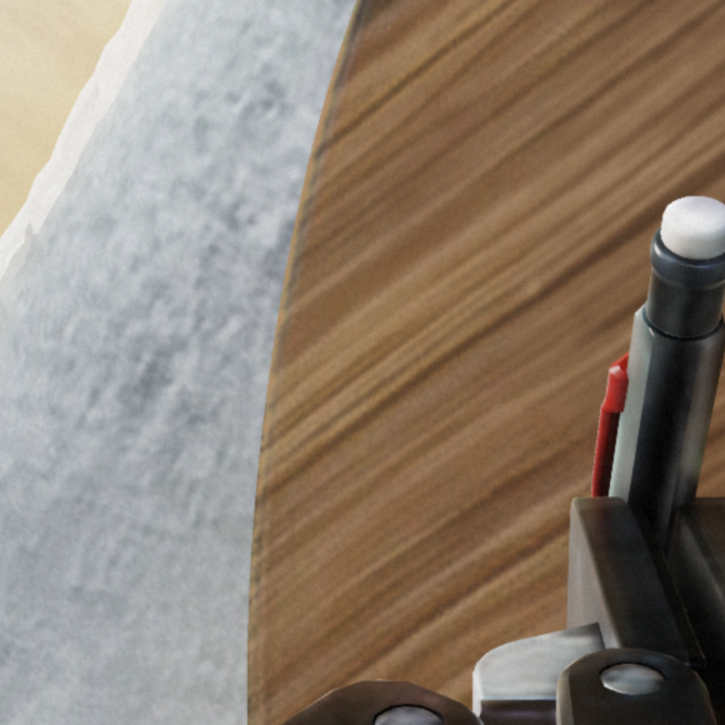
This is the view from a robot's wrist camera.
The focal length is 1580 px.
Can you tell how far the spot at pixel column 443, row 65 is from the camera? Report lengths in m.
approx. 0.395 m
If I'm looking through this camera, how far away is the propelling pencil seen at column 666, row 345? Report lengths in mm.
approx. 149 mm
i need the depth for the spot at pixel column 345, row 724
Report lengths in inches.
approx. 4.6 in
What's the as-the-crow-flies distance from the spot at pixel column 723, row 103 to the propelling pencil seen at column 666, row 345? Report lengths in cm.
approx. 24.0 cm
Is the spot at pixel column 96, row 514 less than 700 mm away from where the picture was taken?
no
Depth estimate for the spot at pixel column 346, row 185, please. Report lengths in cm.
approx. 40.5 cm
